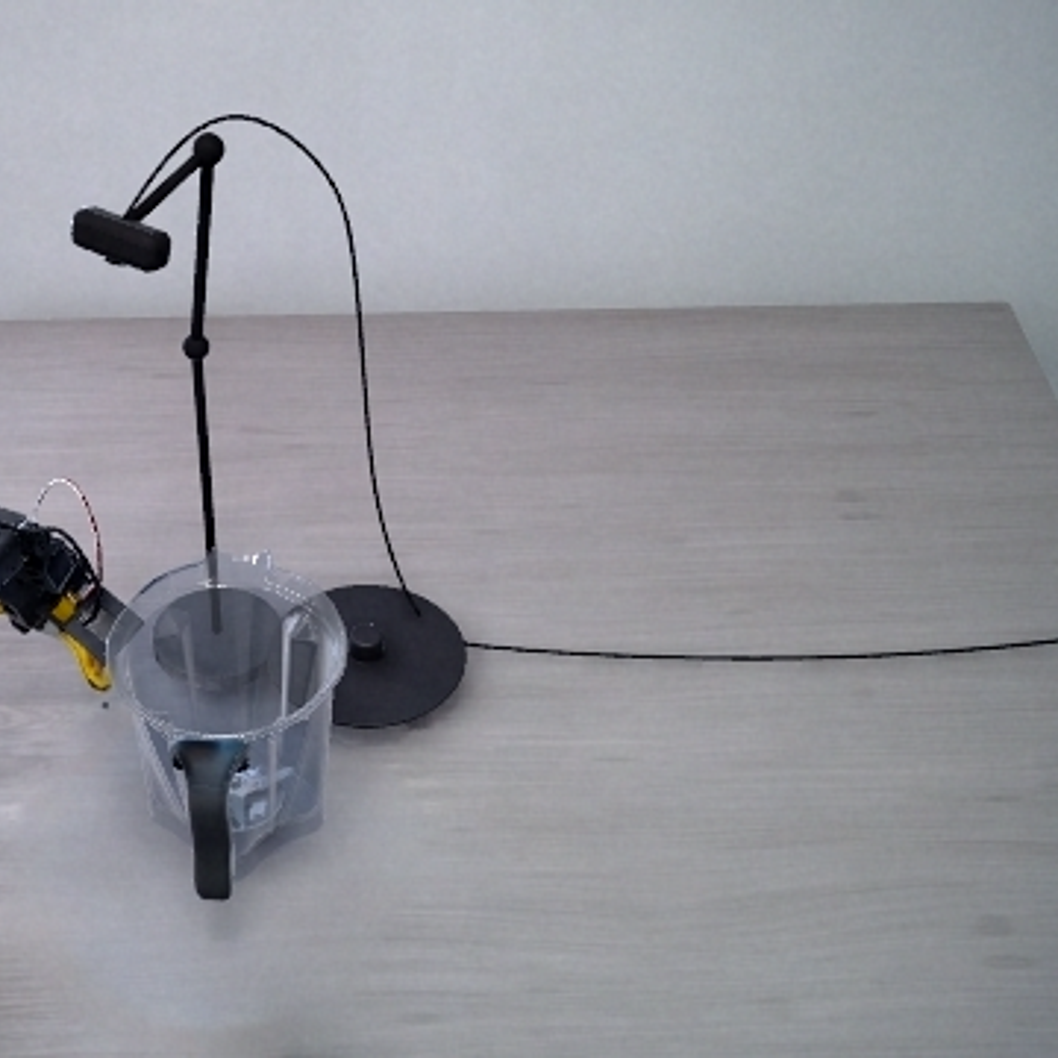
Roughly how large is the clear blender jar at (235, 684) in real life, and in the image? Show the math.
True size ~ 24.0 cm
Endpoints: (199, 561), (284, 845)
Size in pixels = sqrt((284 - 199)**2 + (845 - 561)**2) = 296 px
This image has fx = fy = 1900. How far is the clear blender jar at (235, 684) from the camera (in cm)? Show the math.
Depth = focal length * true size / size in pixels = 1900 * 24.0 / 296 = 154.1 cm
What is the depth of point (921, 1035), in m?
1.402
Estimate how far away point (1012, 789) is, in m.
1.579
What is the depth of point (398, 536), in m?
1.825
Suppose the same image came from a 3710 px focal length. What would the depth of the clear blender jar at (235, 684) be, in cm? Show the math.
Depth = focal length * true size / size in pixels = 3710 * 24.0 / 296 = 300.8 cm
